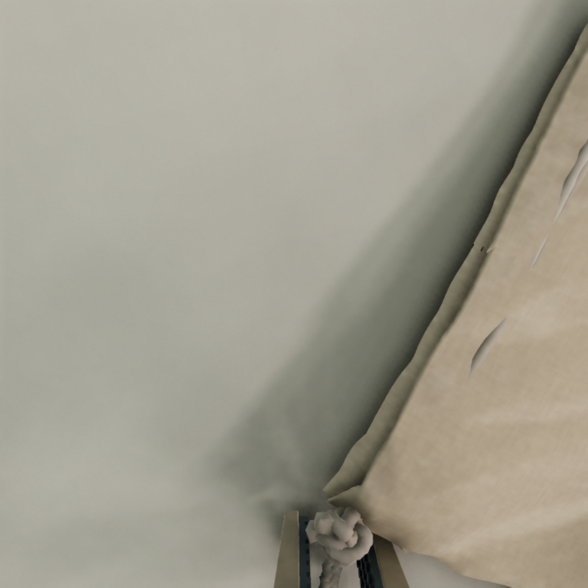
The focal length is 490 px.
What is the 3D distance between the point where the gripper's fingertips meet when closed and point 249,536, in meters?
0.03

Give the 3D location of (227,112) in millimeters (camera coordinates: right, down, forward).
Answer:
(-20, -55, 147)

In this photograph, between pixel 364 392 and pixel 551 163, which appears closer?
pixel 551 163

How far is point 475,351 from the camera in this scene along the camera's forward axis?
126mm

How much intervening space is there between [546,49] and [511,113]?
0.02 metres

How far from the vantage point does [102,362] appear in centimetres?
16.3

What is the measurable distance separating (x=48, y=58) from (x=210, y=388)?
4.51 inches

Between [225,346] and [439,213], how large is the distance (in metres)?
0.08

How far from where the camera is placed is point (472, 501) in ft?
0.43

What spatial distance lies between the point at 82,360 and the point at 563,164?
0.15 metres

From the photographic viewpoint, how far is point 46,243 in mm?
159

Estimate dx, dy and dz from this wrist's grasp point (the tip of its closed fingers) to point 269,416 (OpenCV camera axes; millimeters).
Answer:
(-21, -40, 4)

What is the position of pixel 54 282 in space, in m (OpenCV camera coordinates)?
(-0.079, -0.004, 0.161)

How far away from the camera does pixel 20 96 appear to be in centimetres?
15.3

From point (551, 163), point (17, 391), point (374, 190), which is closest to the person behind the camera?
point (551, 163)

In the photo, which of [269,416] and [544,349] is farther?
[269,416]

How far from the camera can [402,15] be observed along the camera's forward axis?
0.14m

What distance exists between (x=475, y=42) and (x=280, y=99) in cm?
5.7

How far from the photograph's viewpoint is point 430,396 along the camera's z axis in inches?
4.95

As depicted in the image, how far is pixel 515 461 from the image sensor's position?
0.424 ft

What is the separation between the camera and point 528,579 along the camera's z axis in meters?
0.15

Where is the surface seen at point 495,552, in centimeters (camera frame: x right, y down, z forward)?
(5.9, 7.6, 14.3)

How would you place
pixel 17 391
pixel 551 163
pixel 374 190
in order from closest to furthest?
pixel 551 163
pixel 374 190
pixel 17 391

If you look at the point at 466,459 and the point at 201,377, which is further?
the point at 201,377

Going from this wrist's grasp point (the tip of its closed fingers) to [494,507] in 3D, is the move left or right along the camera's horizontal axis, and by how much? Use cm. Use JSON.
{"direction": "right", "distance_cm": 4.2}

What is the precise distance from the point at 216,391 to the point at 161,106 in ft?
0.30

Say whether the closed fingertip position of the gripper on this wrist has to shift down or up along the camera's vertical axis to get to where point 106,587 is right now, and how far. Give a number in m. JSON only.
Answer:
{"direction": "down", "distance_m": 0.026}
